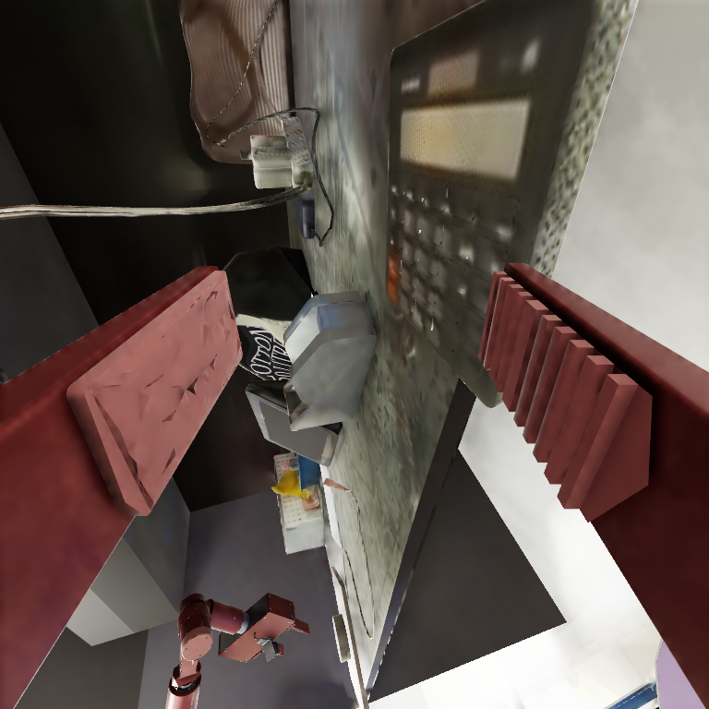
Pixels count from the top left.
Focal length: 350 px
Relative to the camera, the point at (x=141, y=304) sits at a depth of 5 cm.
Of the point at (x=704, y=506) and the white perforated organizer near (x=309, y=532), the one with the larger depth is the white perforated organizer near (x=309, y=532).
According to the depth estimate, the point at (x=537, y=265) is 11 cm from the camera.
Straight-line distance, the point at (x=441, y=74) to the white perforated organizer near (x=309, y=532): 127 cm.
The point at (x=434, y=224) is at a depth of 16 cm.
